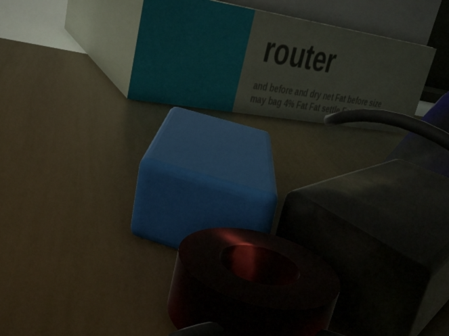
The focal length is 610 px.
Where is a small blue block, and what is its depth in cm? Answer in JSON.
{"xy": [228, 175], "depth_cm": 20.7}
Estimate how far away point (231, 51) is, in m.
0.415
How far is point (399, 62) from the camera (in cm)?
47.6
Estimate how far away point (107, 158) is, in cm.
28.5
